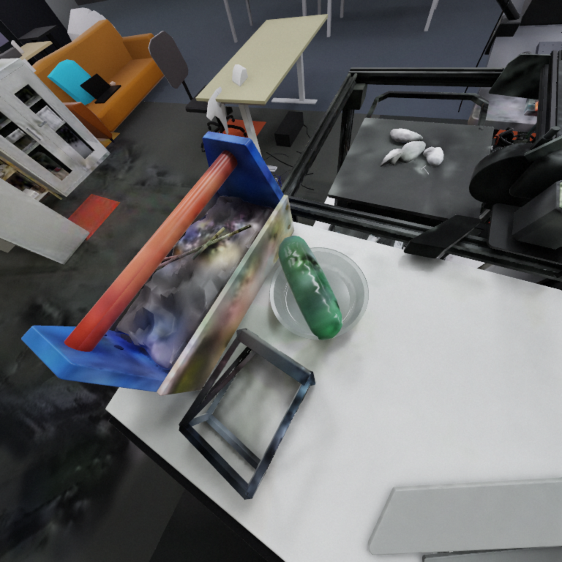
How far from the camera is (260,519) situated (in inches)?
7.28

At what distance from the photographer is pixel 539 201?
200mm

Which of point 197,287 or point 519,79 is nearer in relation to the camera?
point 197,287

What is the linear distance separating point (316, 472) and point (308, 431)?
0.104 ft

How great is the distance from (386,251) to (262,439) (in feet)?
0.86

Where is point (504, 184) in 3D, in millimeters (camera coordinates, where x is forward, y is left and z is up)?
(240, -261, 113)

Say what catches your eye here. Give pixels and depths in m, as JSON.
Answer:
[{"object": "green cylinder", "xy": [314, 275], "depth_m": 0.210}, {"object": "tool box", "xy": [206, 246], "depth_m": 0.235}]

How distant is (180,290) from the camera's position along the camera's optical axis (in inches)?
9.00

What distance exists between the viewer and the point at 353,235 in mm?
742

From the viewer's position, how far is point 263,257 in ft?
0.82

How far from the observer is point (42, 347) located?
0.470 ft

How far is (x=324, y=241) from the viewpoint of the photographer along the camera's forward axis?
0.29 metres

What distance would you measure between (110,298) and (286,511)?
24.0 centimetres

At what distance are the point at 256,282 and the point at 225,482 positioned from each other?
0.673 ft

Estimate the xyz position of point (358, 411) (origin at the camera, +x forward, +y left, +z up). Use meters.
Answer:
(0.204, -0.078, -0.130)

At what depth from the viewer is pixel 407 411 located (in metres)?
0.20

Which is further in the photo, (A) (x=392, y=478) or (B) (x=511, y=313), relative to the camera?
(B) (x=511, y=313)
